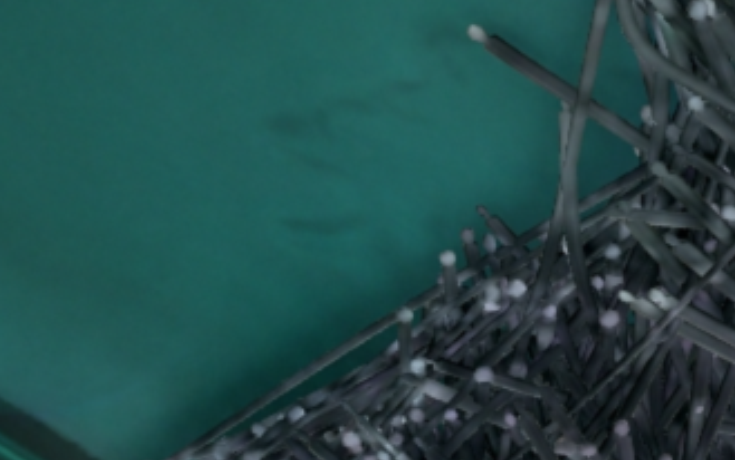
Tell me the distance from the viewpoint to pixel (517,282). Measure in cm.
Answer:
16.3 cm
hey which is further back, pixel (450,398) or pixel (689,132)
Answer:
pixel (450,398)
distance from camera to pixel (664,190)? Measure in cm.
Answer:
15.1 cm
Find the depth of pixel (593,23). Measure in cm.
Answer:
13.9 cm
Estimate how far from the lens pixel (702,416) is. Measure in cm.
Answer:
17.3 cm
